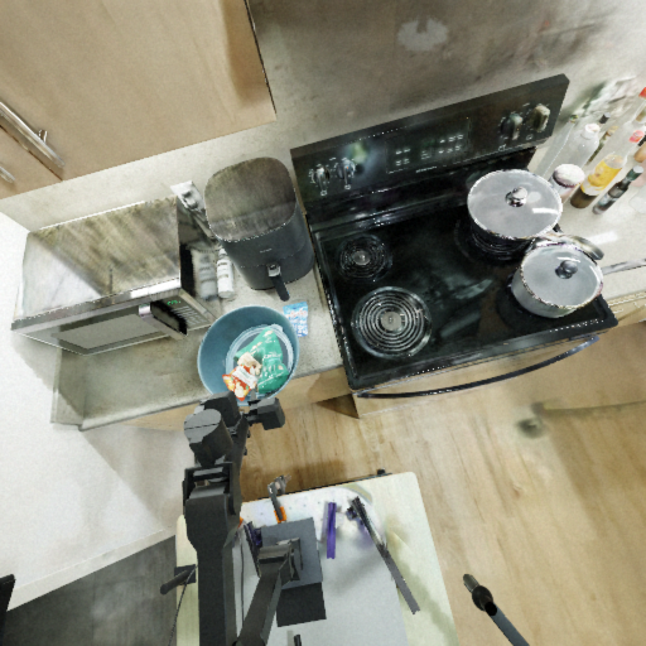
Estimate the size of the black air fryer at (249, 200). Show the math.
Physical size ≈ 29.9 cm
Endpoints: (237, 162), (270, 262)
Size in pixels = √((270 − 237)² + (262 − 162)²) = 105 px
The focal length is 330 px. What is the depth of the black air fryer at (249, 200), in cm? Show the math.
Depth = focal length × physical size / size in pixels = 330 × 29.9 / 105 = 94.0 cm
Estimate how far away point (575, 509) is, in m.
1.520
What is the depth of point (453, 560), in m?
1.507
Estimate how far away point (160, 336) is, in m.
1.071
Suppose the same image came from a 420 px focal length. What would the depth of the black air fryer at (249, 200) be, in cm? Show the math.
Depth = focal length × physical size / size in pixels = 420 × 29.9 / 105 = 119.6 cm
